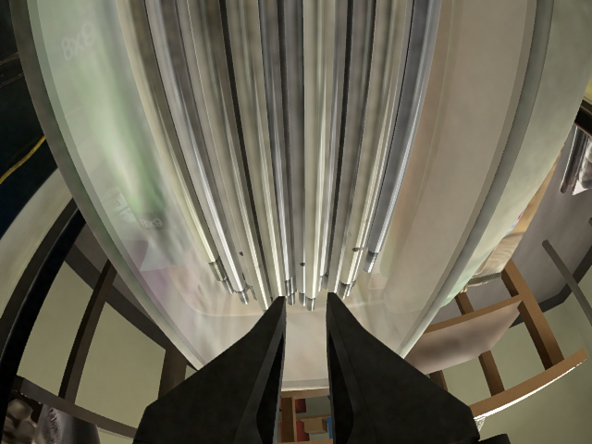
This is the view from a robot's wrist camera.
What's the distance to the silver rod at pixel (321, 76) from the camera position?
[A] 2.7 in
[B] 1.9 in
[A]
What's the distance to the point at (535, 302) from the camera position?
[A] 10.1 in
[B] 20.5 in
[B]
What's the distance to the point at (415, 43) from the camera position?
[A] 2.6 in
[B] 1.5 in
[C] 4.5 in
[A]
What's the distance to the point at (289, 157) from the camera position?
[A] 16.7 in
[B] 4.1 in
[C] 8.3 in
[B]
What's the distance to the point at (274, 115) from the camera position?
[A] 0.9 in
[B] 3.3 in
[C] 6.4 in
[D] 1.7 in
[B]
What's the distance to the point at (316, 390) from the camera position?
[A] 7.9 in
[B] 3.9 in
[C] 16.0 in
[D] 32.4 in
[D]
